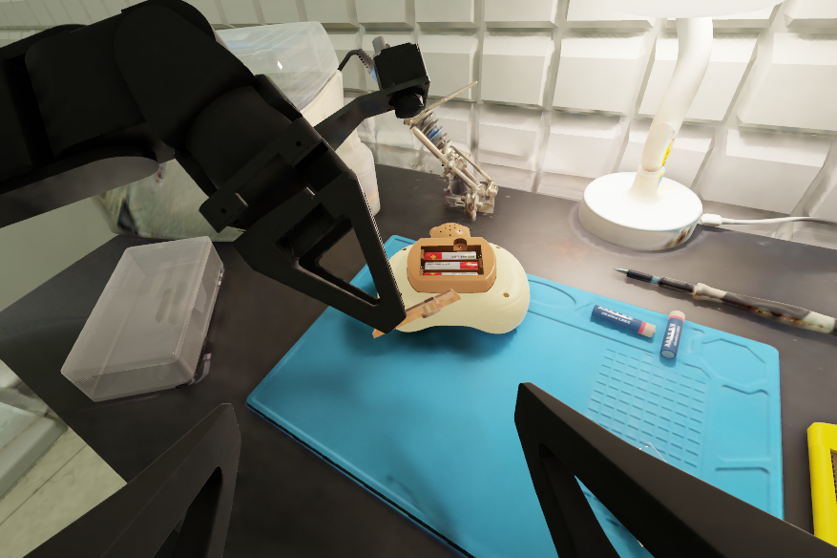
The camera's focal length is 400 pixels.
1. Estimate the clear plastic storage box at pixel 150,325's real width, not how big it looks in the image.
11.0 cm.
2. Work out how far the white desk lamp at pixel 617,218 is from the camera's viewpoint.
37.9 cm.
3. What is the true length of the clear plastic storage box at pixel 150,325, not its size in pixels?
16.8 cm.
